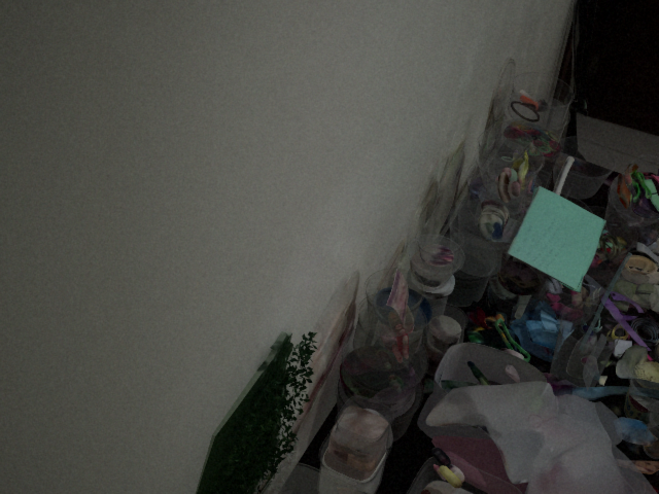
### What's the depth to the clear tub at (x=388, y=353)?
I'd say 6.2 feet.

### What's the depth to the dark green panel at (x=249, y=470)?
I'd say 5.4 feet.

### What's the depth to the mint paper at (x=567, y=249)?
I'd say 7.2 feet.

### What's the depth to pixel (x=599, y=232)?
I'd say 7.4 feet.

